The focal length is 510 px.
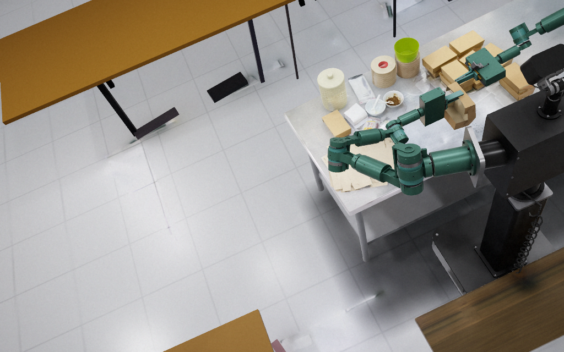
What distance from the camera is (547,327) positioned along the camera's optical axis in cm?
215.8

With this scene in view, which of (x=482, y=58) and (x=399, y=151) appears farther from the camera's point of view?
(x=482, y=58)

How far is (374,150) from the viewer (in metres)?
2.456

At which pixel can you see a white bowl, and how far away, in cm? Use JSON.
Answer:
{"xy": [381, 108], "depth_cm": 258.2}

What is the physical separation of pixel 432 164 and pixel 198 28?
2.111 m

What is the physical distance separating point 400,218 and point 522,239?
2.575 ft

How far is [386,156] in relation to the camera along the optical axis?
2425mm

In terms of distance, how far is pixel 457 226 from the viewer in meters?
2.553

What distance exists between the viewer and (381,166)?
1750mm

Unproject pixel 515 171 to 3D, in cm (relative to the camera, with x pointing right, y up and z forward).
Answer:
(72.6, 1.3, 159.9)

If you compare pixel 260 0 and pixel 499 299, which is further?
pixel 260 0

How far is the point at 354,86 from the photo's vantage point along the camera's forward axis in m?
2.696

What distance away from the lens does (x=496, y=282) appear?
2300 millimetres

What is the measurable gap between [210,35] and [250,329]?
1.814 metres

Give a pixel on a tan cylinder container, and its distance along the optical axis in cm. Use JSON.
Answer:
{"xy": [383, 83], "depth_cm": 263.6}

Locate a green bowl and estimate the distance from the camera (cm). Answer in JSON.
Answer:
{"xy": [406, 54], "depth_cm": 260.6}

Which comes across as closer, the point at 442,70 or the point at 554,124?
the point at 554,124

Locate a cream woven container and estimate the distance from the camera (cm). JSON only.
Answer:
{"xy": [335, 98], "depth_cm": 256.0}

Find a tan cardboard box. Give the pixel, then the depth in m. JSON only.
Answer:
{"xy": [459, 114], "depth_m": 2.160}

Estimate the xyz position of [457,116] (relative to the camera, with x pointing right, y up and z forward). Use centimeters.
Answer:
(73.6, 24.8, 215.3)

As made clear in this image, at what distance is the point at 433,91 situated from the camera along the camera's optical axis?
1.995 meters

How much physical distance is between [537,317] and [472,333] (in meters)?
0.278
